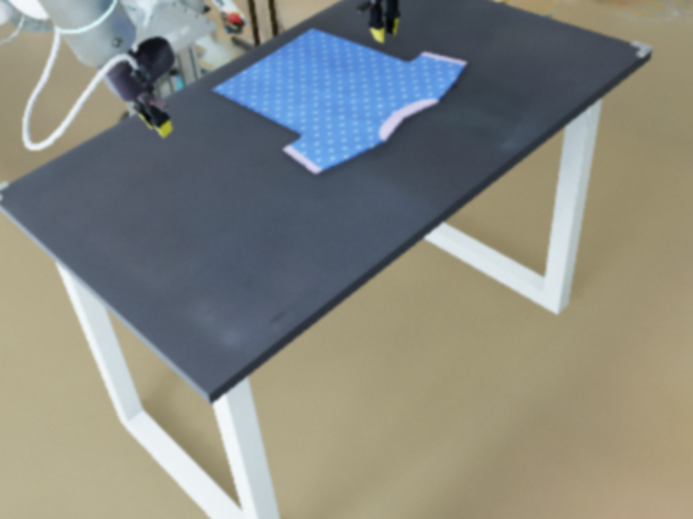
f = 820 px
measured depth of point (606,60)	170 cm
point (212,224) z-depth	141 cm
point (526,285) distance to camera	224 cm
